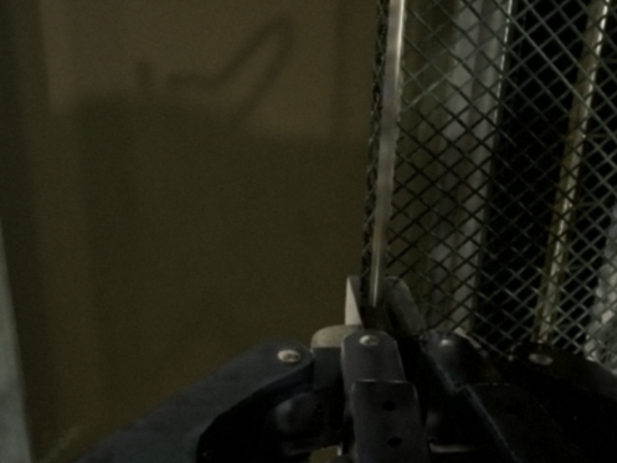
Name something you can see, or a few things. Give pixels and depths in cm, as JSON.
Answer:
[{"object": "frying basket", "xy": [394, 26], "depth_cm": 12.6}]

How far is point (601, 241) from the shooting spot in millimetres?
359

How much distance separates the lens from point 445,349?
0.123 m

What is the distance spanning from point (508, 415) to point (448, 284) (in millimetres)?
257

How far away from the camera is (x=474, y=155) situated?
316 millimetres

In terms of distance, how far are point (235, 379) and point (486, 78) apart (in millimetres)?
243

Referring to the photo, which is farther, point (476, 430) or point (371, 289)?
point (371, 289)

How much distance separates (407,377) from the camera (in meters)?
0.137

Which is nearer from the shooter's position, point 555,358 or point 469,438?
point 469,438

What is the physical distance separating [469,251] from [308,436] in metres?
0.227

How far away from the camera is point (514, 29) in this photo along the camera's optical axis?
0.288m

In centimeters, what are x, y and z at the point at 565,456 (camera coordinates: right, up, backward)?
(3.8, -3.3, -8.7)

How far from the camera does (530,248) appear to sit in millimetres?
335

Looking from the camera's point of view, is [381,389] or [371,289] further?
[371,289]

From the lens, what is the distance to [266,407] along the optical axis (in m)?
0.109

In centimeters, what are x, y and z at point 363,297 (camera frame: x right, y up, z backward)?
(1.4, -1.7, -15.3)

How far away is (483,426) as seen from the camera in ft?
0.314
